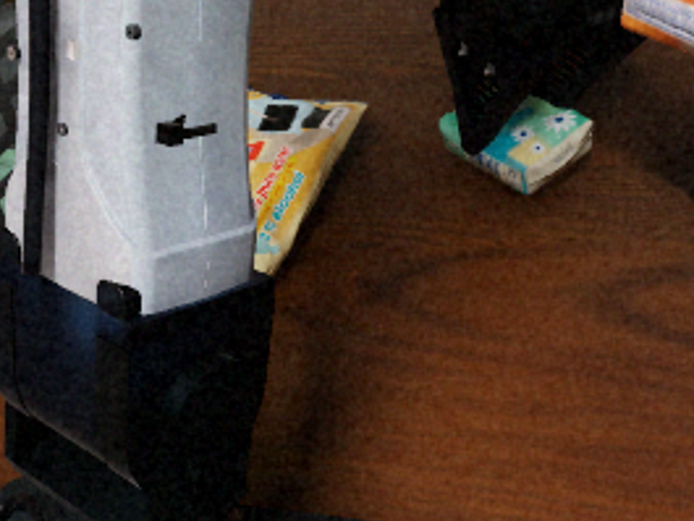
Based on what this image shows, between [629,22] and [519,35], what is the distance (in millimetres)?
57

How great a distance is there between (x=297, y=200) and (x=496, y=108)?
120 millimetres

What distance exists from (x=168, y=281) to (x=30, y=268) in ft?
0.13

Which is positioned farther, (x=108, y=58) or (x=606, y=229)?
(x=606, y=229)

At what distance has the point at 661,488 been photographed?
367 mm

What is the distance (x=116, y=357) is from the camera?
229 mm

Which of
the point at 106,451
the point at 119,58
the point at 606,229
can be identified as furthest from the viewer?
the point at 606,229

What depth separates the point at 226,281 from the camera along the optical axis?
0.833ft

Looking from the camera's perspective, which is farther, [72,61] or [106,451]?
[106,451]

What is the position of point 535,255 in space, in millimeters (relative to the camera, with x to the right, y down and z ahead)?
(99, -1, 486)

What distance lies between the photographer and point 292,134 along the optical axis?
0.55 metres

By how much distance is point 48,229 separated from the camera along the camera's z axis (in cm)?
24.0

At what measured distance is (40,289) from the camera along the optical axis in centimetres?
24.6

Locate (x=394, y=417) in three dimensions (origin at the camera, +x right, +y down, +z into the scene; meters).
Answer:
(0.021, 0.076, 0.416)

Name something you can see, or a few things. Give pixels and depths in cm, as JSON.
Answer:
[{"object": "teal green pack", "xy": [556, 137], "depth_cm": 50.6}]

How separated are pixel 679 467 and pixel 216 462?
8.40 inches

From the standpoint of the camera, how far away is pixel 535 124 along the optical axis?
1.689 ft

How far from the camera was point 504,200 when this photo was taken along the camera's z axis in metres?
0.53
